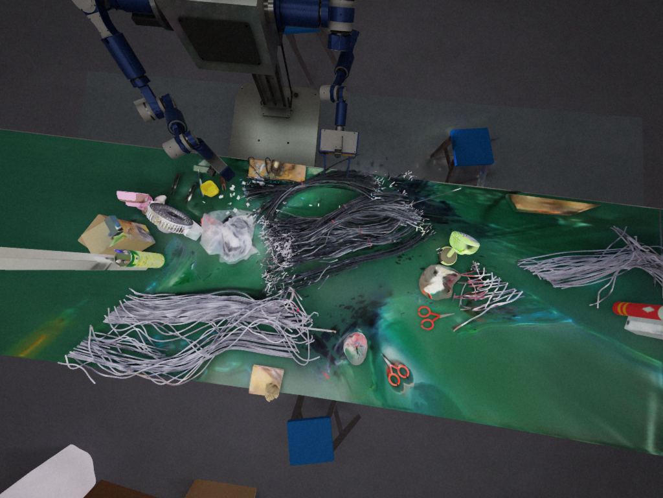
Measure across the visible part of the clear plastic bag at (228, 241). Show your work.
True size ≈ 24.2 cm
Endpoints: (228, 210), (228, 264)
Size in the image = 264 − 210 = 54 px
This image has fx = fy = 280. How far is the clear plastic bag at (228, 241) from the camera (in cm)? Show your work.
Distance from the camera = focal length × true size / size in the image = 280 × 24.2 / 54 = 125.5 cm
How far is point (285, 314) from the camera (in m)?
1.14
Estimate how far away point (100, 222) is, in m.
1.08
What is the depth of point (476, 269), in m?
1.21
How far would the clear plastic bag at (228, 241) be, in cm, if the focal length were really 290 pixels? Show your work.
Distance from the camera = focal length × true size / size in the image = 290 × 24.2 / 54 = 130.0 cm
